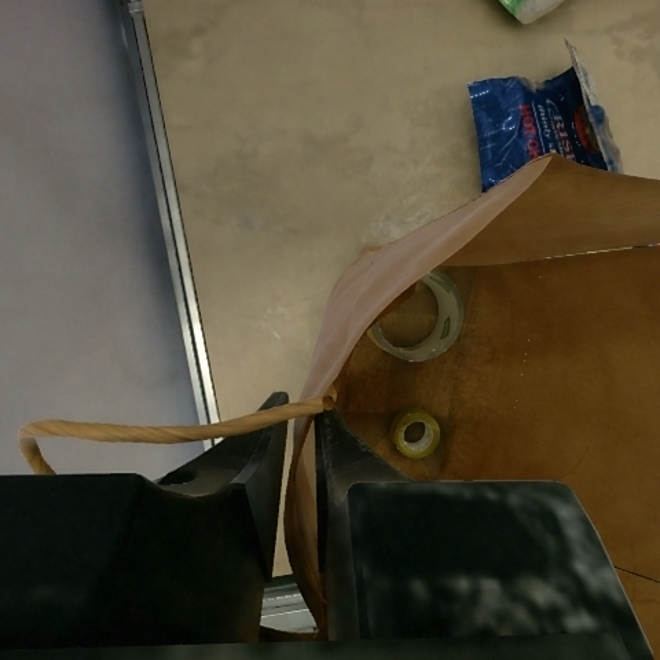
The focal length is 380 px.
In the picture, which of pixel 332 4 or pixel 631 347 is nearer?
pixel 631 347

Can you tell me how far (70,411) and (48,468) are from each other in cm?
18.4

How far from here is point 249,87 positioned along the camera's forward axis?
1.294 ft

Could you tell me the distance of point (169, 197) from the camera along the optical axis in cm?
41.8

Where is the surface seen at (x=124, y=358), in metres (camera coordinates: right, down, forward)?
(-0.184, 0.025, 0.341)

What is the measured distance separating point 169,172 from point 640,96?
1.660 ft

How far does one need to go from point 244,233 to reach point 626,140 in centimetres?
41.4

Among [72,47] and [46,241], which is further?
[72,47]

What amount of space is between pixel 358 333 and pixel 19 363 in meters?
0.234

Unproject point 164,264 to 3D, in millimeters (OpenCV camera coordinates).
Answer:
(-200, -79, 458)

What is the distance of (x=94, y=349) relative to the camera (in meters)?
0.301

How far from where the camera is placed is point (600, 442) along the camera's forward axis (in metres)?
0.265

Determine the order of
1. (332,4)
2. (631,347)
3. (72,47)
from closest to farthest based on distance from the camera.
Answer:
(631,347)
(72,47)
(332,4)

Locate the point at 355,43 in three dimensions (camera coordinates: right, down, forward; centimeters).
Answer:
(2.6, -29.9, 39.0)

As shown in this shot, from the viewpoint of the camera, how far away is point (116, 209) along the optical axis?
36.8 centimetres

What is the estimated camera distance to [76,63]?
0.340 meters

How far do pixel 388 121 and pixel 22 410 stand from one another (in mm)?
399

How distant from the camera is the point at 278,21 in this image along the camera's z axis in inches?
15.34

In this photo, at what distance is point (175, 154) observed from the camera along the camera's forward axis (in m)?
0.400

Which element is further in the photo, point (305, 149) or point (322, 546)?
point (305, 149)

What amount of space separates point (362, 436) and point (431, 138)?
0.325 m

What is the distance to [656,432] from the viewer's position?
0.759 feet

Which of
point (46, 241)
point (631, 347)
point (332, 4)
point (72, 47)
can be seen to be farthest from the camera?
point (332, 4)
